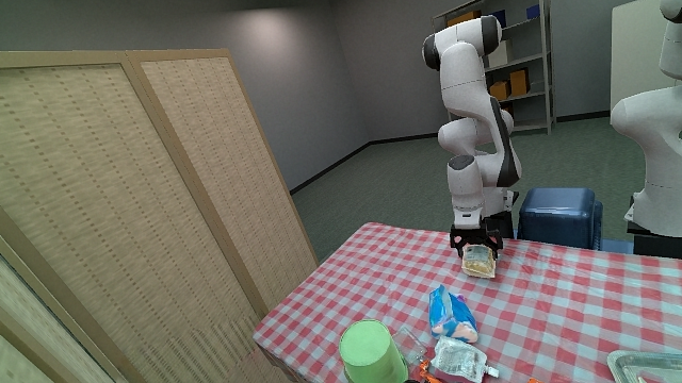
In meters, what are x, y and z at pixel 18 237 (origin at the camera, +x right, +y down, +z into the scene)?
(-0.705, 0.101, 0.616)

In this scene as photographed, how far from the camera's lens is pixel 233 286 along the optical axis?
3.734ft

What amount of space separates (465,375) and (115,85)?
3.982 feet

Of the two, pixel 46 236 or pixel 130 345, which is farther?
pixel 130 345

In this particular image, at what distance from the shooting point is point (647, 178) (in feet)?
2.553

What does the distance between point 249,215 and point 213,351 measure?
0.538m

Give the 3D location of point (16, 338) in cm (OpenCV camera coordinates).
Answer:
(-31.7, 14.4, 27.5)

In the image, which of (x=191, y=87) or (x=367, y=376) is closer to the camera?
(x=367, y=376)

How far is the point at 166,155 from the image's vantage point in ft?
3.179

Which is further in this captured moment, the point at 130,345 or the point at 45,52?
the point at 130,345

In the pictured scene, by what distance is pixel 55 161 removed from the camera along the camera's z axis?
2.317ft

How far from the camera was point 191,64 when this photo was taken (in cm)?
111.1

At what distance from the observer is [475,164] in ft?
2.478

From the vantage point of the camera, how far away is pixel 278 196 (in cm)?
148.0

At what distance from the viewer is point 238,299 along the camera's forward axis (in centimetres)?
114.7

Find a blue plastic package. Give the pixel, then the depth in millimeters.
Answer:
[442, 307], 723 millimeters

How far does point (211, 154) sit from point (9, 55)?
567 mm

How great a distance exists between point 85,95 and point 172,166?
29.4 centimetres
